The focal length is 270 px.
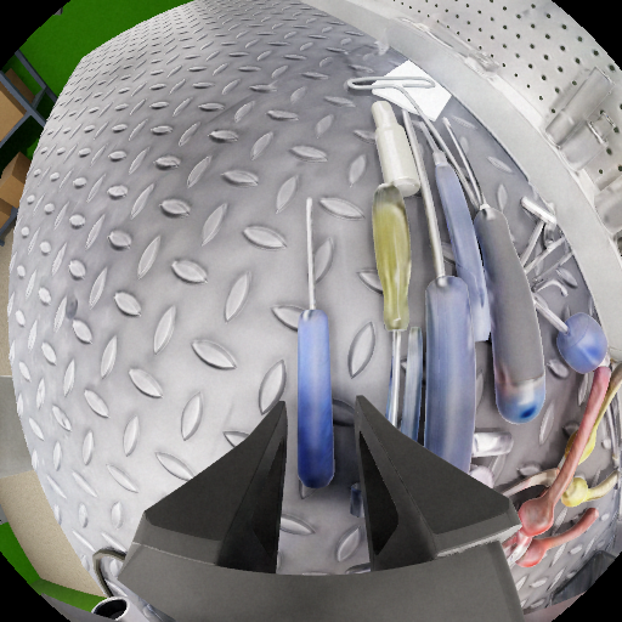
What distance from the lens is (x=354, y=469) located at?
11.4 centimetres

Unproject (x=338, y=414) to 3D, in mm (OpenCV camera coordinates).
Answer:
(13, 48, 119)

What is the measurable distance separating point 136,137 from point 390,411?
11.02 inches

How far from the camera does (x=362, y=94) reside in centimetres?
16.7

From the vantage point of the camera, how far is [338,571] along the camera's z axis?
0.330 ft

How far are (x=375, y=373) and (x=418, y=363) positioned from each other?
2.1cm

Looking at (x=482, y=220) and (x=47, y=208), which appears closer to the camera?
(x=482, y=220)

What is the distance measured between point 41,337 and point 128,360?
0.104 m

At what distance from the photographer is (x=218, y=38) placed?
8.11 inches

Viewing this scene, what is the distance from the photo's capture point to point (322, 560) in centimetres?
10.3

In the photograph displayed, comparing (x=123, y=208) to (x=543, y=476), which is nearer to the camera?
(x=543, y=476)

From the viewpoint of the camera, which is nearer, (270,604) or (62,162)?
(270,604)

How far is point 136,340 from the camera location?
0.131 m

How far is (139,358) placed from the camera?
12.9cm

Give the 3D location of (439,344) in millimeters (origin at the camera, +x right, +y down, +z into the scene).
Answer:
(55, 14, 107)

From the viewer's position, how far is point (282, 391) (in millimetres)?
123

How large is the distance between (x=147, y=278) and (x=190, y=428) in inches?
3.47

